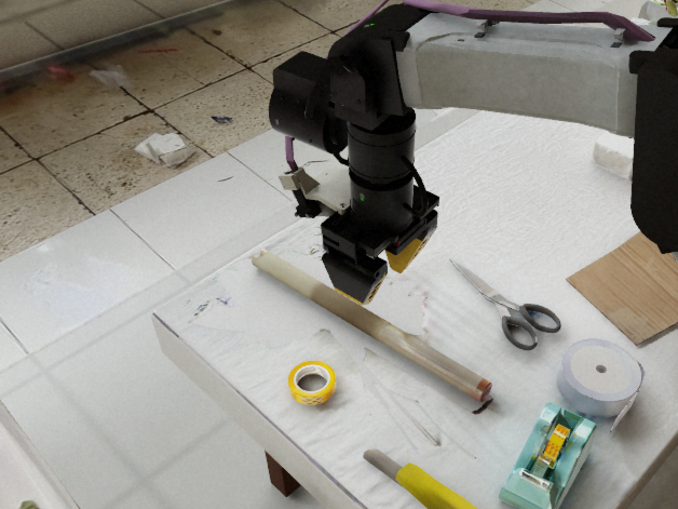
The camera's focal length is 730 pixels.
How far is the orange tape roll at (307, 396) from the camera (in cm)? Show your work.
Actual span ~ 4.8 cm
Opposite edges: (288, 383), (335, 383)
Span in the image = 335 - 288 = 47 px
Distance from the camera = focal length * actual span / span in the image = 730 * 4.8 / 47 = 74.6 cm
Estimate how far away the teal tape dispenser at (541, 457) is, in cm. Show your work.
Actual span ~ 5.8 cm
Opposite edges: (523, 448), (576, 476)
Span in the image = sqrt((576 - 523)**2 + (476 - 448)**2) = 60 px
Distance from the camera = focal length * actual span / span in the image = 730 * 5.8 / 60 = 70.6 cm
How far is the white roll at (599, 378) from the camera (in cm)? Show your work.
Actual span ~ 8.6 cm
Opposite edges: (564, 351), (632, 403)
Span in the image = sqrt((632 - 564)**2 + (403 - 351)**2) = 86 px
Distance from the camera = focal length * actual span / span in the image = 730 * 8.6 / 86 = 73.0 cm
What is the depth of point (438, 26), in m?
0.516
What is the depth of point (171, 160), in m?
1.653
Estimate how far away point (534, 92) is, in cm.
48.5
